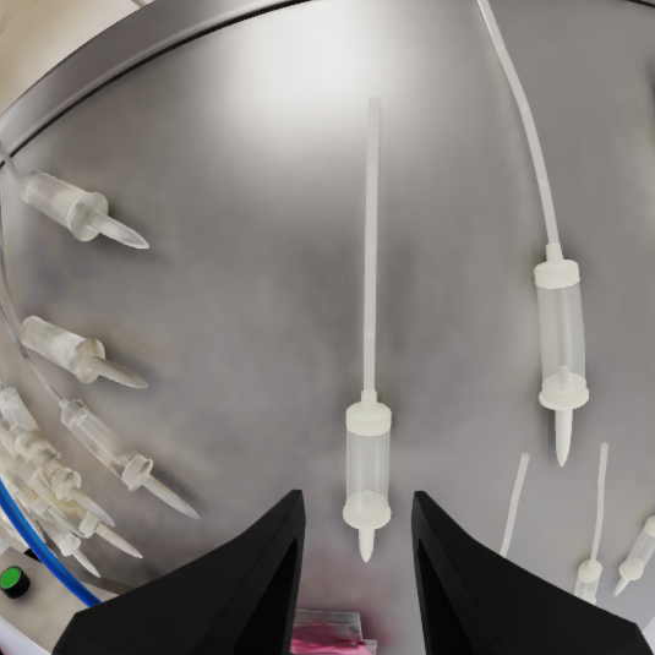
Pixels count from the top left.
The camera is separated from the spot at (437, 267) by 10.0 centimetres.
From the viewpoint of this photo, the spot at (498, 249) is 9.5 centimetres away.
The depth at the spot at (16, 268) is 12.2 centimetres.
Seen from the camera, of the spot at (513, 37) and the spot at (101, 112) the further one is the spot at (101, 112).
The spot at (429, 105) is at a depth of 8.6 centimetres.
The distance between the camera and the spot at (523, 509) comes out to 12.2 centimetres.
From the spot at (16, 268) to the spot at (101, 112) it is 8.6 centimetres.
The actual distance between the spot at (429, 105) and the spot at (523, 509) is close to 16.1 centimetres.
